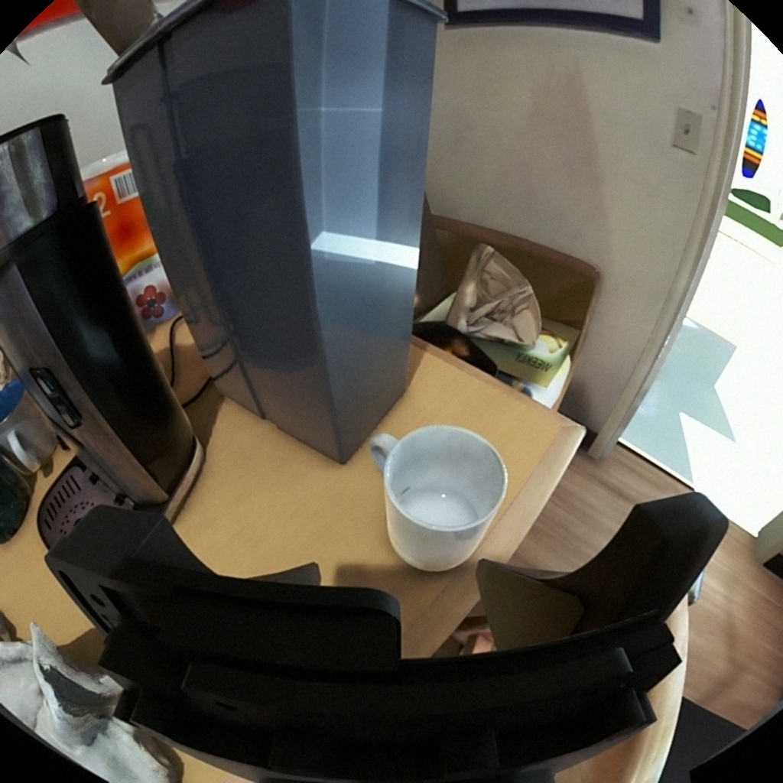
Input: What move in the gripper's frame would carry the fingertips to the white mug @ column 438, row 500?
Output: 3.6 centimetres to the right, 5.8 centimetres down, 12.2 centimetres forward
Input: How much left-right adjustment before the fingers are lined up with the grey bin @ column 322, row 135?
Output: 3.5 centimetres to the left
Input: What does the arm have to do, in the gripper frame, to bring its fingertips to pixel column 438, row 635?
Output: 3.0 centimetres to the right, 11.0 centimetres down, 2.4 centimetres forward
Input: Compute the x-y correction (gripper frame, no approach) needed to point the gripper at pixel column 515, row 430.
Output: 12.3 centimetres to the right, 3.3 centimetres down
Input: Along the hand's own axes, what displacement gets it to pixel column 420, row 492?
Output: 2.2 centimetres to the right, 5.3 centimetres down, 12.7 centimetres forward
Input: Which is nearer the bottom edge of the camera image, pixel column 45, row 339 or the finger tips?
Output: the finger tips
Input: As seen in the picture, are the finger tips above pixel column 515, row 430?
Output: no
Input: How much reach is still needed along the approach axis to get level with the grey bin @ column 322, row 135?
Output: 6.4 centimetres
